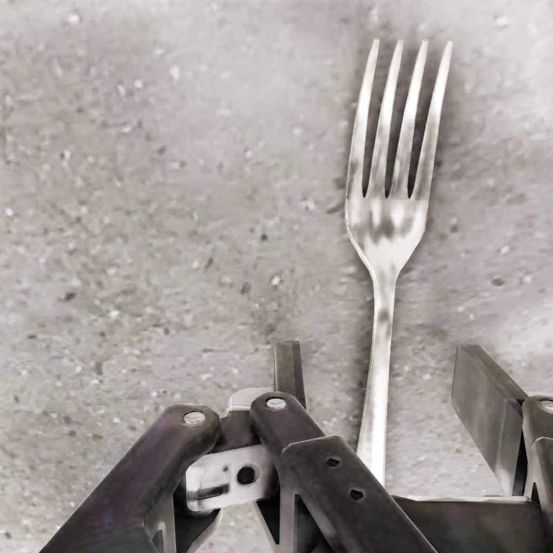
Where along the depth axis is the silver fork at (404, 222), counting from the camera? (Unit: cm) Roughly is fine. Answer in a sentence.
It's roughly 16 centimetres from the lens.
The silver fork is the target. How far do I shift sideways and vertically to align? (Unit: cm) Roughly is fine. Tell me briefly.
About 1 centimetre right and 5 centimetres up.
Point (459, 56) — left of the gripper or not?
no
Which way is point (524, 250) from the fingertips, left or right, and how far? (Unit: cm) Roughly is fine. Tell me briefly.
Looks like 5 centimetres right.
